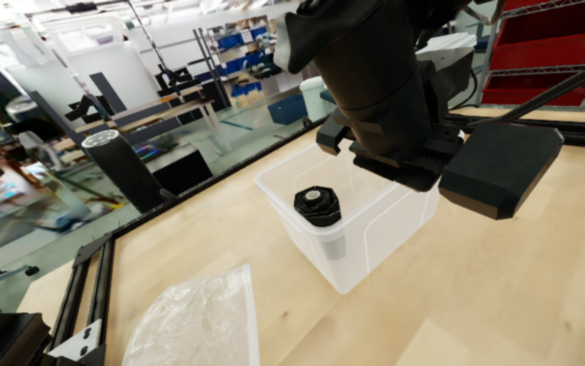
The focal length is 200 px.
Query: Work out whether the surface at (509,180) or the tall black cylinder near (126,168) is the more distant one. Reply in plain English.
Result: Farther: the tall black cylinder near (126,168)
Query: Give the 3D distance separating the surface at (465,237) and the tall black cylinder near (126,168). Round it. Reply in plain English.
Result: I'd say 1.14 metres.
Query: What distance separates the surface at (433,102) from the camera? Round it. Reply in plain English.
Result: 0.15 metres.
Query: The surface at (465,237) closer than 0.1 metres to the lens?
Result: no
